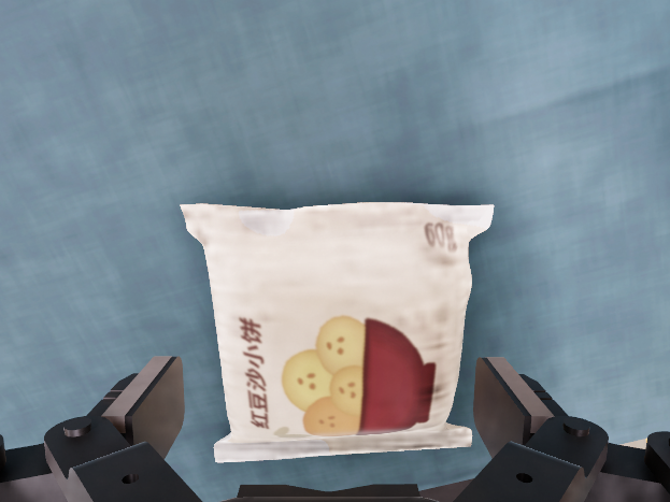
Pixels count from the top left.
**Question:** I need the actual distance from pixel (321, 254) to the white packaged snack at (360, 319), not the on-screen one. Measure in millimetres.
**Answer:** 24mm

**Question:** Verify: pixel (282, 501) has smaller depth from the camera than the white packaged snack at (360, 319).
**Answer:** yep

**Question:** Depth to pixel (137, 389), please. Measure in millimetres.
**Answer:** 123mm

**Question:** Next, the distance between pixel (282, 501) and pixel (573, 477). Measure in millimetres.
**Answer:** 47mm

